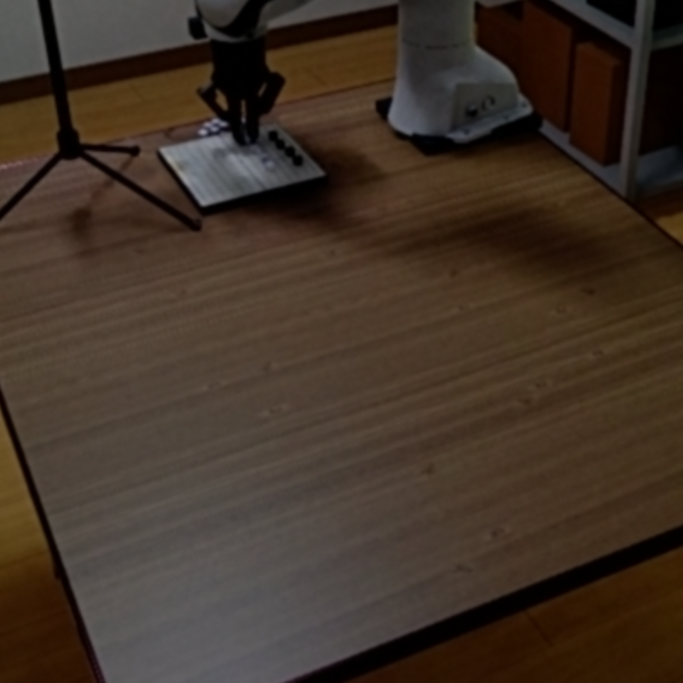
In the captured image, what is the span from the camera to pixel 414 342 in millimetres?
1475

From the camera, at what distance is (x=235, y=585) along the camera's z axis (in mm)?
1185

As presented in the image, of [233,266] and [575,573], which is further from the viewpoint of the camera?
[233,266]

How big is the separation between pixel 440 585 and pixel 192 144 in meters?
0.914

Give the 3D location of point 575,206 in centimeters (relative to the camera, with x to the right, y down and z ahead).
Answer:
(32.5, -18.8, 171.3)

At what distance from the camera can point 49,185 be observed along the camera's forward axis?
1802mm

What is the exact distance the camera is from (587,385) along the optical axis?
4.588 ft

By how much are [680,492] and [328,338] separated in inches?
17.86

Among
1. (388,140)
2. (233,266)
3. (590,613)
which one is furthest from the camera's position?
(590,613)

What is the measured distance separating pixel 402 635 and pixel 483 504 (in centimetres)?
18.2

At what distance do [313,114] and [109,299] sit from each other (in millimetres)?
551

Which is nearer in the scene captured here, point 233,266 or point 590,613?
point 233,266

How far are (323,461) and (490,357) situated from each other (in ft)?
0.833

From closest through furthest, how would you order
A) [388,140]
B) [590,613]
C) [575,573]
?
[575,573], [388,140], [590,613]

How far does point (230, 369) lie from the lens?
1445 millimetres

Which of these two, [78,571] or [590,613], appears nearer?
[78,571]

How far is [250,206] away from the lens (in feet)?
5.705

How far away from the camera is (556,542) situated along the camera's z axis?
1.210 m

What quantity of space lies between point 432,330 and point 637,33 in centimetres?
150.7

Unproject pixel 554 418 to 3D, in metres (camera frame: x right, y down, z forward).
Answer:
(0.232, 0.084, 1.356)

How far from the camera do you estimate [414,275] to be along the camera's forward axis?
5.211 ft

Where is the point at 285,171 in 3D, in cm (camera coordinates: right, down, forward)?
(-8.0, -24.3, 178.2)

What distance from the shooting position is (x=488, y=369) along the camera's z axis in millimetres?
1427
